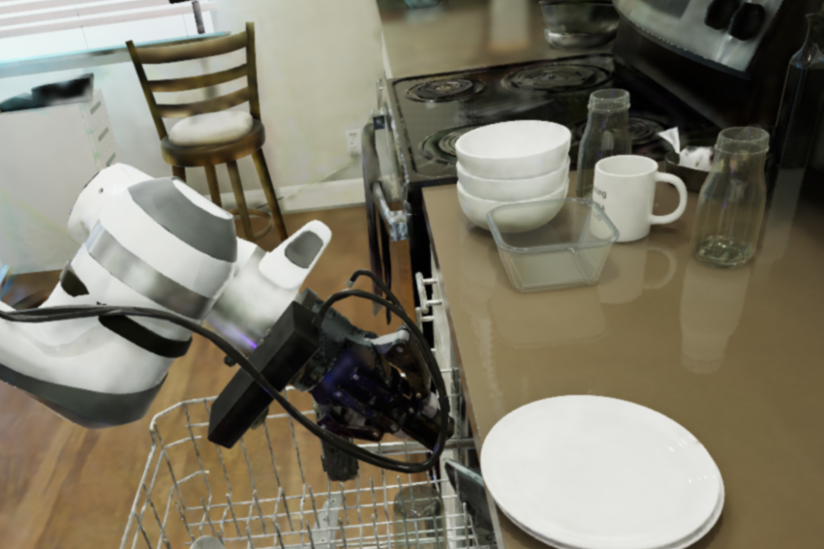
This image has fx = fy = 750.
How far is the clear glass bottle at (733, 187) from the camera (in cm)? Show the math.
Actual size ≈ 17.4 cm
Edges: (718, 268), (746, 126)
Size in pixels = √((746 − 718)² + (268 − 126)²) = 145 px
Depth = focal length × actual size / size in pixels = 750 × 17.4 / 145 = 90.0 cm
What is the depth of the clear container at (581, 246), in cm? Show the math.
Actual size ≈ 14.6 cm
Edges: (498, 250), (618, 237)
Size in pixels = √((618 − 498)² + (250 − 237)²) = 121 px
Depth = focal length × actual size / size in pixels = 750 × 14.6 / 121 = 90.5 cm
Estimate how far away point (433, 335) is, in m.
1.50
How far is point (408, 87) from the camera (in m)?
1.87
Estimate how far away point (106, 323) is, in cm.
48.4
